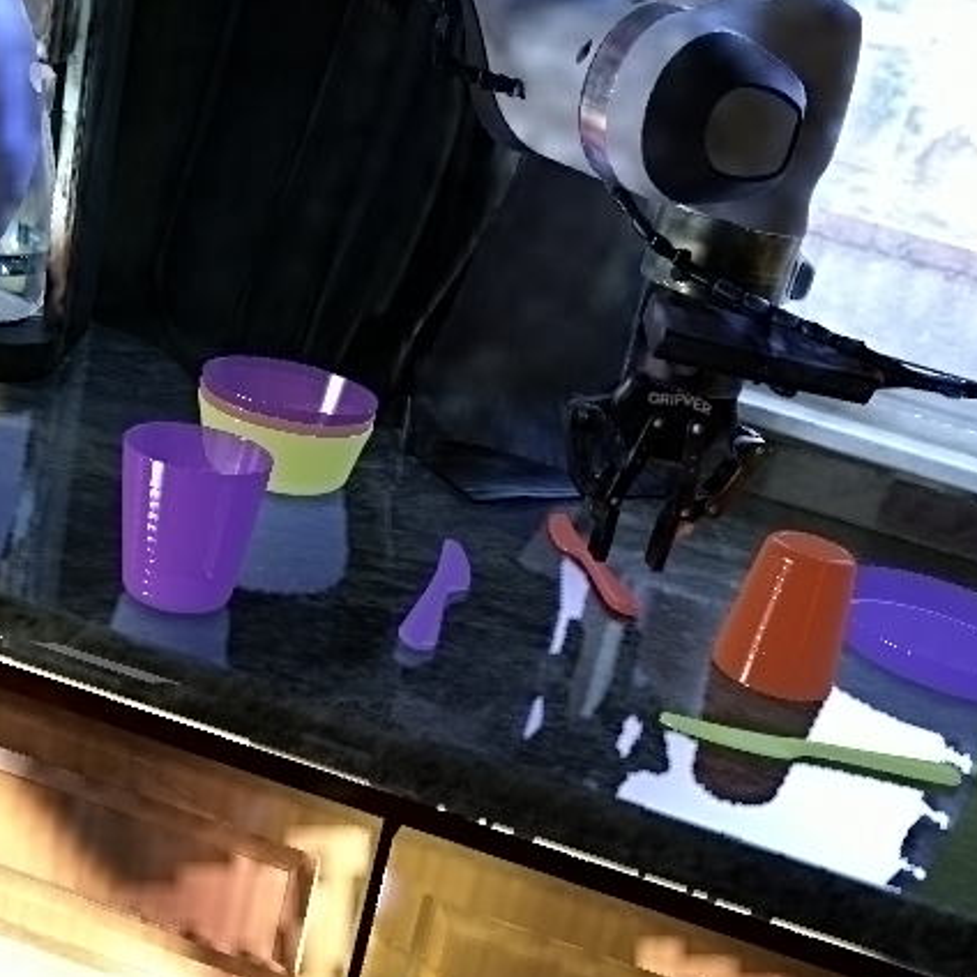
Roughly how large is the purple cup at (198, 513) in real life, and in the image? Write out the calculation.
True size ≈ 10.5 cm
Edge pixels: (198, 423), (198, 612)
Size in the image = 612 - 423 = 189 px
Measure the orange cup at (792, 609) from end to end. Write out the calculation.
True size ≈ 10.0 cm
Edge pixels: (765, 693), (817, 537)
Size in the image = √((817 - 765)² + (693 - 537)²) = 164 px
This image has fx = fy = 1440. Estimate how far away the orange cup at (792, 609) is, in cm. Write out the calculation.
Depth = focal length × true size / size in the image = 1440 × 10.0 / 164 = 87.8 cm
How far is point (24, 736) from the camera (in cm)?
76.5
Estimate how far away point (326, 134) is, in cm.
117.1
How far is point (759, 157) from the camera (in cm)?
75.7
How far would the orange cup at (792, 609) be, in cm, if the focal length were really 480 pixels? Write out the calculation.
Depth = focal length × true size / size in the image = 480 × 10.0 / 164 = 29.3 cm
